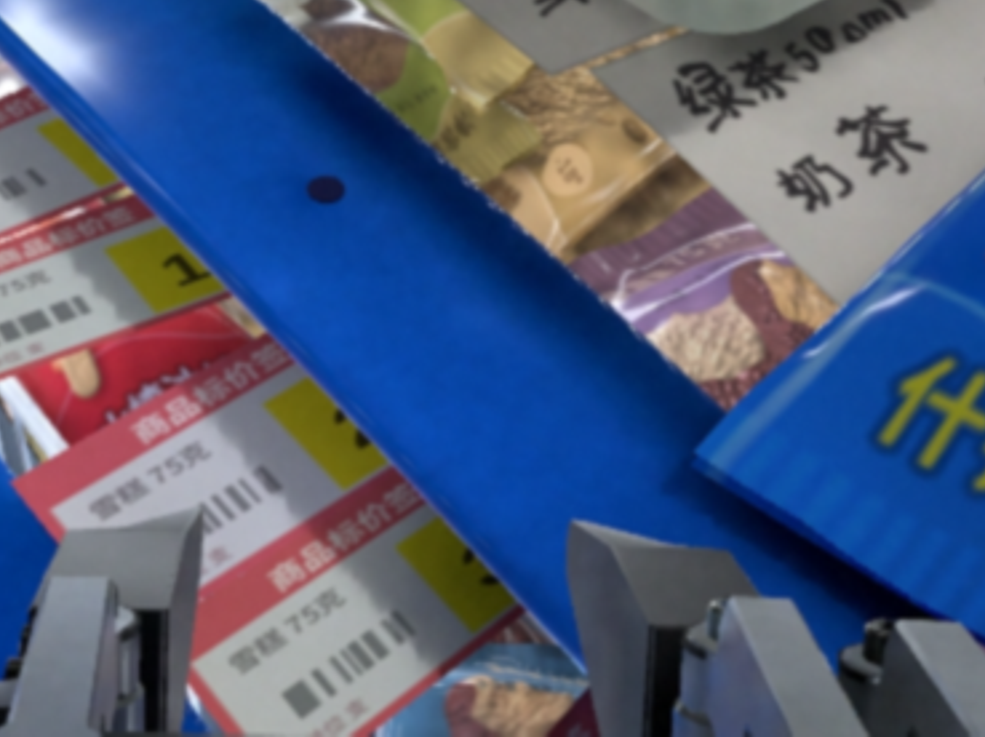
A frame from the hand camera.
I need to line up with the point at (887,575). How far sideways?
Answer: The side-to-side move that centers the gripper on the point at (887,575) is 70 mm right.
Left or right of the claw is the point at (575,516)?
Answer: Relative to my fingers, the point at (575,516) is on my right.
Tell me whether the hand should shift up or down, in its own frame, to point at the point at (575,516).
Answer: To aim directly at the point at (575,516), the end effector must shift, in its own frame, down.
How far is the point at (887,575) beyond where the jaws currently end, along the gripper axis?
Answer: To be level with the point at (887,575), the gripper must still advance 27 mm.
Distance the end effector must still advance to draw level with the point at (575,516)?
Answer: Depth-wise, along the approach, the point at (575,516) lies in front of the fingers by 41 mm.
